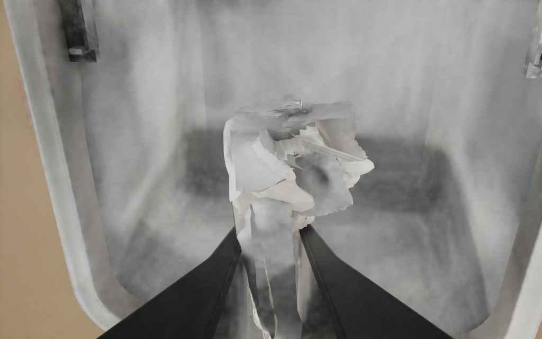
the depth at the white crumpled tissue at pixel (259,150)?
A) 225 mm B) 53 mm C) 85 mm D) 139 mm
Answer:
C
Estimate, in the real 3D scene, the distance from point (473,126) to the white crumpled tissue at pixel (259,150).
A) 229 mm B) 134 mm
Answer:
B
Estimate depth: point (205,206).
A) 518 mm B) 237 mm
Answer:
B
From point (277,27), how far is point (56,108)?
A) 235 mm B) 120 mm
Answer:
B
